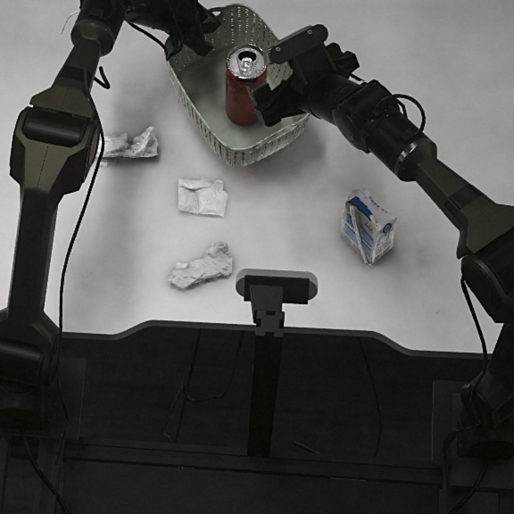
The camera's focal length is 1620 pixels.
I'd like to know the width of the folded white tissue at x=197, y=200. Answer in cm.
It's about 7 cm across.
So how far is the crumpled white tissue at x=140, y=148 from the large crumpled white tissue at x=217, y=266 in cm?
Around 21 cm, point to point.
